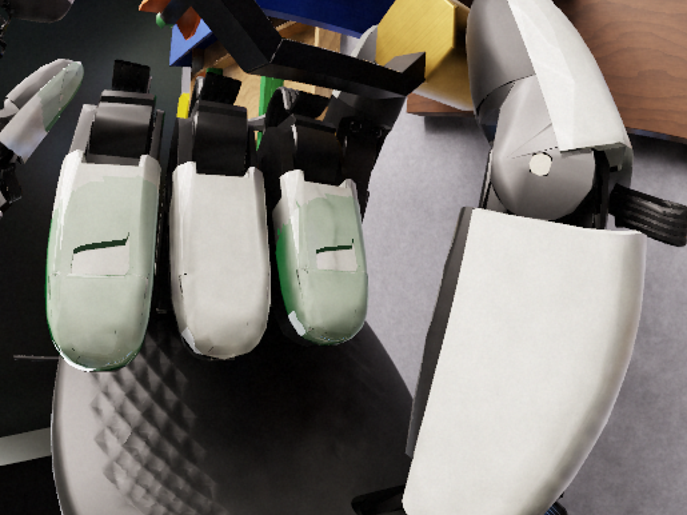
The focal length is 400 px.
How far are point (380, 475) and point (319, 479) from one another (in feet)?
0.044

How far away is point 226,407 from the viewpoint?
0.248 ft

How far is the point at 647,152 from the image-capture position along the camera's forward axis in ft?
0.400

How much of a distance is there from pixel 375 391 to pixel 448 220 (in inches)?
5.24

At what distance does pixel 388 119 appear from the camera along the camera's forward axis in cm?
10.8

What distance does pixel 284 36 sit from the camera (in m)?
0.293

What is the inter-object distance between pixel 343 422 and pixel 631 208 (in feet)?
0.236

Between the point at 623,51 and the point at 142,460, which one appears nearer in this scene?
the point at 142,460

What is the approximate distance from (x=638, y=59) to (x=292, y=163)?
13.5cm

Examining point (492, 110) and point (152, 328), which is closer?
point (492, 110)

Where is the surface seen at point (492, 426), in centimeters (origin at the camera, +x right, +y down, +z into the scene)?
(1.9, 2.1, 4.6)

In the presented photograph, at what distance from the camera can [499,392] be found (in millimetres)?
46

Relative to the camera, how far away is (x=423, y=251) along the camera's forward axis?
0.223 meters

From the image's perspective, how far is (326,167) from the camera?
0.275 ft

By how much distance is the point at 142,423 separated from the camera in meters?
0.064

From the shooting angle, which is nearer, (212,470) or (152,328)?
(212,470)

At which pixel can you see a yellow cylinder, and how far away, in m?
[432, 67], 0.079 m

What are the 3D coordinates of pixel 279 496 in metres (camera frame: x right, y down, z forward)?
(-0.012, 0.044, 0.064)
